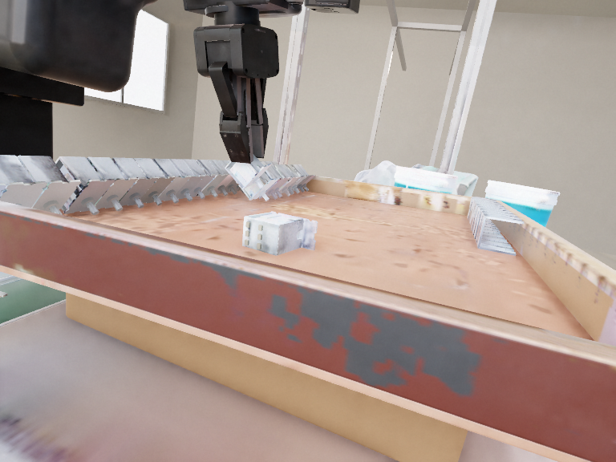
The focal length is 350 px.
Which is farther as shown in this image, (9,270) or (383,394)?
(9,270)

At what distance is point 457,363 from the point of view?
10.0cm

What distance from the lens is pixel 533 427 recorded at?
9.5 cm

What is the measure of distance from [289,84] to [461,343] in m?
1.16

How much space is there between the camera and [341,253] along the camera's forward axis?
0.847 ft

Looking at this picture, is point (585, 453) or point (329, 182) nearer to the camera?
point (585, 453)

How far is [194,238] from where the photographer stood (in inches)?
10.05

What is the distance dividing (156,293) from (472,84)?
1079mm

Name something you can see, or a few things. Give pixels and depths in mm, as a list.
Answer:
- plastic housing (507, 251): 317 mm

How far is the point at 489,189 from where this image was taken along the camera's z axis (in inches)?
26.64

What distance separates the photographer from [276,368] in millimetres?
221

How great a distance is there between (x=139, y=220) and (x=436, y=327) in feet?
0.86

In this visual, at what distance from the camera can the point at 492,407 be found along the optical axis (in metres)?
0.10

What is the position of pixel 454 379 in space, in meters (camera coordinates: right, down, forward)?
(0.042, 0.043, 0.101)

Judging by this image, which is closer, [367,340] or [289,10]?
[367,340]

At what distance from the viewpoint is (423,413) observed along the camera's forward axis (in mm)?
107

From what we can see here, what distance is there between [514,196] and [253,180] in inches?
19.17

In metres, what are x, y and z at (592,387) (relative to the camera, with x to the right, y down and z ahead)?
(0.072, 0.040, 0.089)
